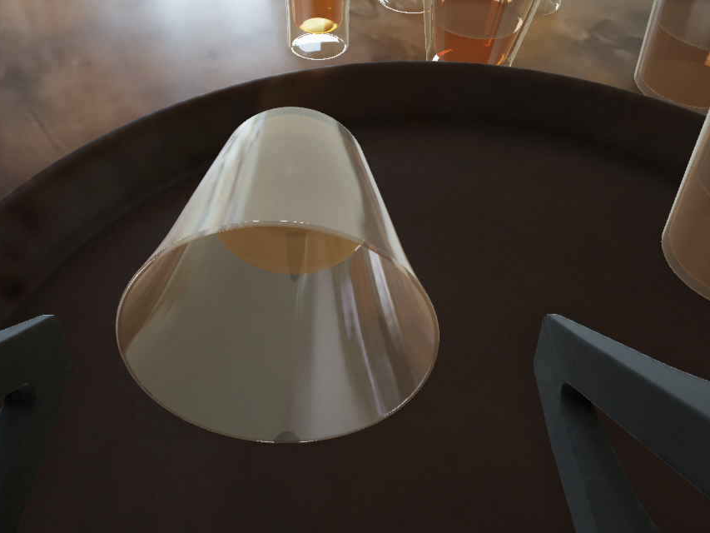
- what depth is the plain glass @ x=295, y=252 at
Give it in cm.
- 20.1 centimetres.
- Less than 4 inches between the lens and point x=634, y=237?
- No.
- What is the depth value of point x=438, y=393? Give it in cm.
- 17.9 centimetres.
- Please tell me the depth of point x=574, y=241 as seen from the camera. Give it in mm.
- 223 millimetres.
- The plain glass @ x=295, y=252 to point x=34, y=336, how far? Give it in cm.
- 10.2 centimetres.
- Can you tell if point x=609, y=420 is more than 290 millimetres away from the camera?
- No.
